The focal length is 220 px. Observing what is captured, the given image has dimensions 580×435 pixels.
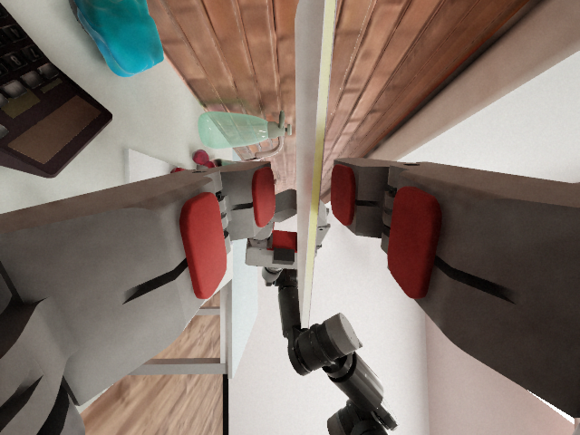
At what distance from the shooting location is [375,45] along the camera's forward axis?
47.8 cm

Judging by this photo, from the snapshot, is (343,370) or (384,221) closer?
(384,221)

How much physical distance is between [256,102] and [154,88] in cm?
30.6

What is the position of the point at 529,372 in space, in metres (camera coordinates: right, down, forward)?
(0.046, 0.030, 0.043)

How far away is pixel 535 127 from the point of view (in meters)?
0.57

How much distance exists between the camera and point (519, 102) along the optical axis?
0.46m

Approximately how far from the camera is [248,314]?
1.39 m

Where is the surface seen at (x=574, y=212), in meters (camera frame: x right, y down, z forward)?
(0.044, -0.001, 0.034)

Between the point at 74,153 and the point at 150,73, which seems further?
the point at 150,73

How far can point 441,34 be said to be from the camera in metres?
0.45

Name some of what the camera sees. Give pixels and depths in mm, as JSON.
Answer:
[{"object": "clear green spray bottle", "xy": [217, 136], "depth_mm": 647}]

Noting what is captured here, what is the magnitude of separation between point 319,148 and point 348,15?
1.500 ft

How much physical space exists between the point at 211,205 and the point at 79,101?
309 millimetres

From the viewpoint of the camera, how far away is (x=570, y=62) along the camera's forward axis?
13.52 inches

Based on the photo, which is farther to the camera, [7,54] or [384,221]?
[7,54]

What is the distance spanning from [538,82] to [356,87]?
0.36 meters

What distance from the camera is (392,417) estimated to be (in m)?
0.51

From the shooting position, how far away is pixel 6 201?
21.1cm
